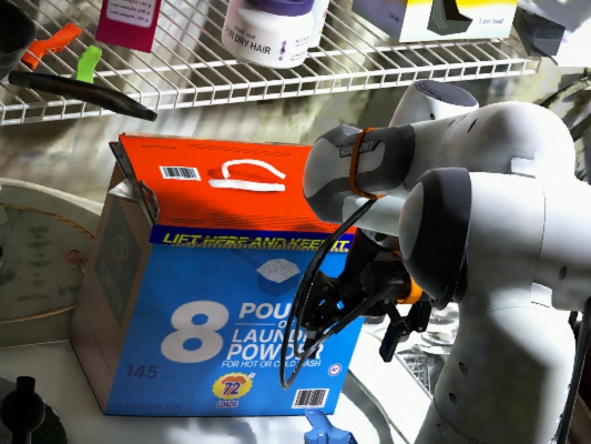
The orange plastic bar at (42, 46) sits 2.98 m from the camera.
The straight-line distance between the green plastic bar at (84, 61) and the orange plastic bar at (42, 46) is 0.06 m.
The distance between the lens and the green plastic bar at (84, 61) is 2.97 m.
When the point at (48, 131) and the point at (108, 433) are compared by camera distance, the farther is the point at (48, 131).
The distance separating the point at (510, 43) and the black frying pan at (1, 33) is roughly 1.10 m.
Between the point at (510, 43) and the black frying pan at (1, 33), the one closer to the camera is the black frying pan at (1, 33).
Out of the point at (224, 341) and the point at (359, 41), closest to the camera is the point at (224, 341).
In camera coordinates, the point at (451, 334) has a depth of 3.26 m.
